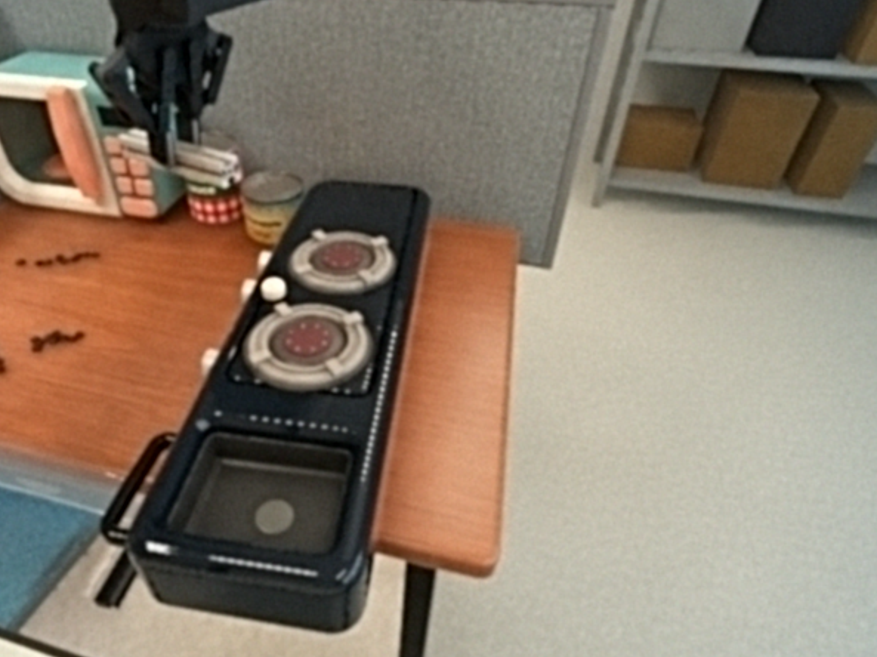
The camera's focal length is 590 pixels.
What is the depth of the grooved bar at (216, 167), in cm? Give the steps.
Physical size ≈ 5.8 cm
Opposite edges: (176, 157), (239, 174)
Size in pixels = √((239 - 176)² + (174 - 157)²) = 65 px
Distance from the camera = focal length × physical size / size in pixels = 590 × 5.8 / 65 = 52.6 cm
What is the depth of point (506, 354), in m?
0.519
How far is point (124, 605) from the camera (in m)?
1.084
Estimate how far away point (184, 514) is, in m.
0.362
